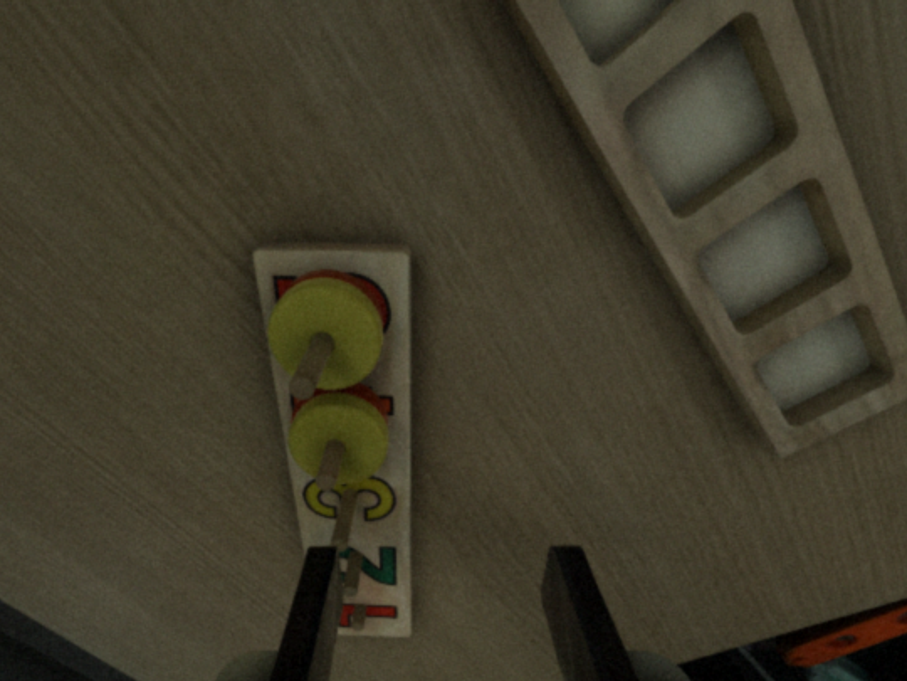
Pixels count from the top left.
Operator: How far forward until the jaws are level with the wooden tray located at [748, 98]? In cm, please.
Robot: approx. 7.8 cm
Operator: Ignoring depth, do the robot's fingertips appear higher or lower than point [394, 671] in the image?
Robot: higher
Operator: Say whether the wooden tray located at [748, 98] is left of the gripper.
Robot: no
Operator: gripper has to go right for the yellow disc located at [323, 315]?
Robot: no
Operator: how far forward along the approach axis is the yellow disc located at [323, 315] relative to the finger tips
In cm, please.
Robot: approx. 5.3 cm
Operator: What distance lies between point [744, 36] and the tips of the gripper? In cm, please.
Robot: approx. 16.4 cm
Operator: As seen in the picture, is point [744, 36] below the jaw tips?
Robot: no
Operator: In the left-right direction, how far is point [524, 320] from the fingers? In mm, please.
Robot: 35 mm to the right
